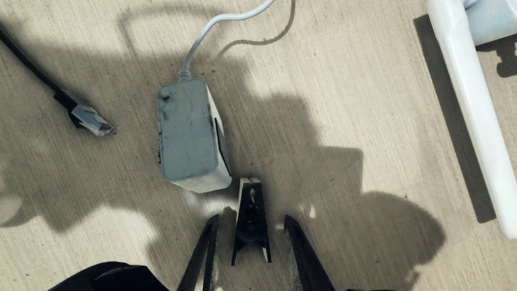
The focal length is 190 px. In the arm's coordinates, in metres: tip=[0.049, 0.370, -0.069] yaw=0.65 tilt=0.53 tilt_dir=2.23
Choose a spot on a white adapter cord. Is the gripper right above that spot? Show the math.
White adapter cord: at (209, 25)
Where the gripper would land: (251, 212)
Gap right in the image ~ -0.026 m
Gap up in the image ~ 0.123 m
Image right, in the arm's axes = (cos(yaw), sin(yaw)) = (cos(0.65), sin(0.65)) = (0.796, 0.605)
Image up, in the arm's axes = (-sin(yaw), cos(yaw)) = (-0.605, 0.796)
Move = gap right * image right + gap up * image up = -0.026 * (0.796, 0.605) + 0.123 * (-0.605, 0.796) = (-0.095, 0.082) m
New position = tip + move = (0.049, 0.370) + (-0.095, 0.082) = (-0.046, 0.452) m
Length of the move = sqrt((-0.095)**2 + 0.082**2) = 0.125 m
Lined up (within 0.02 m)? 0.125 >= 0.02, so no
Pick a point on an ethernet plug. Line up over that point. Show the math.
Ethernet plug: at (74, 113)
Where the gripper would land: (251, 212)
Gap right in the image ~ -0.123 m
Gap up in the image ~ 0.075 m
Image right, in the arm's axes = (cos(yaw), sin(yaw)) = (cos(0.65), sin(0.65)) = (0.796, 0.605)
Image up, in the arm's axes = (-sin(yaw), cos(yaw)) = (-0.605, 0.796)
Move = gap right * image right + gap up * image up = -0.123 * (0.796, 0.605) + 0.075 * (-0.605, 0.796) = (-0.143, -0.015) m
New position = tip + move = (0.049, 0.370) + (-0.143, -0.015) = (-0.094, 0.355) m
Length of the move = sqrt((-0.143)**2 + (-0.015)**2) = 0.144 m
Lined up to begin with (within 0.02 m)? 0.144 >= 0.02, so no
